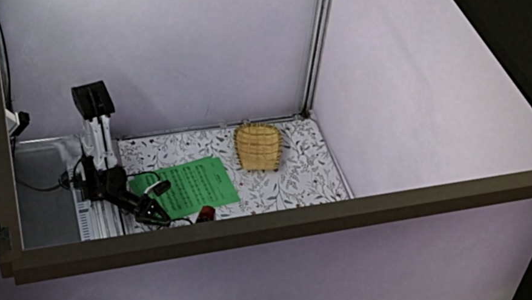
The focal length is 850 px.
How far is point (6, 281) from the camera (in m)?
1.442
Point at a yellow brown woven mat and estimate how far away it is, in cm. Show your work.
Pixel: (258, 146)
Edge pixels: (234, 146), (281, 146)
Size in pixels = 281 - 234 = 47 px
True size ≈ 16.2 cm
Distance from the camera = focal length × true size / size in pixels = 850 × 16.2 / 47 = 293.0 cm
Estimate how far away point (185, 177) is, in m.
2.802
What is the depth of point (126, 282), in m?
1.532
